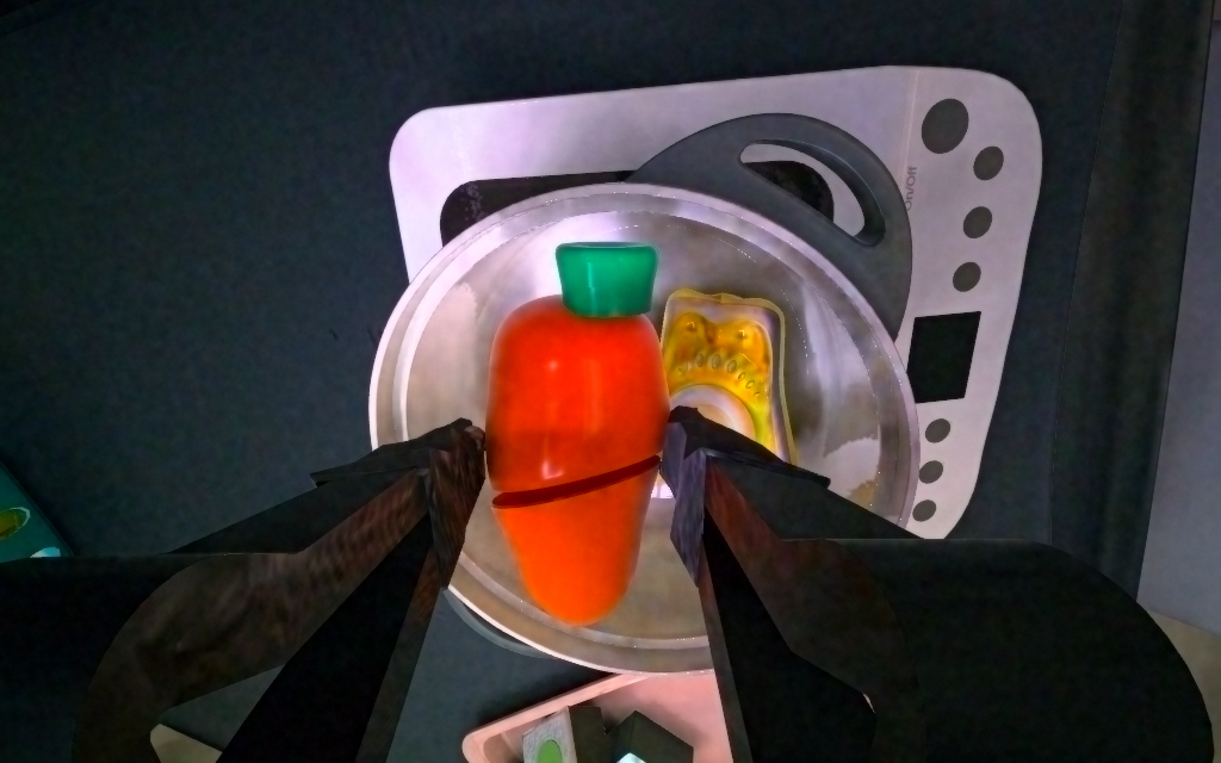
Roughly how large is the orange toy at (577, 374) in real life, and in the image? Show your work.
Actual size ≈ 4.1 cm
Edge pixels: (577, 242), (577, 480)
Size in pixels = 480 − 242 = 238 px
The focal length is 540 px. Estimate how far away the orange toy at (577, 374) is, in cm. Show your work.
Distance = focal length × actual size ÷ size in pixels = 540 × 4.1 ÷ 238 = 9.3 cm
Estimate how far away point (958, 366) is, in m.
0.16
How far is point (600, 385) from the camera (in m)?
0.09
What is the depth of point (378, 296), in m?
0.21
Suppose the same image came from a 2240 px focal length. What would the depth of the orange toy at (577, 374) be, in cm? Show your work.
Distance = focal length × actual size ÷ size in pixels = 2240 × 4.1 ÷ 238 = 38.6 cm
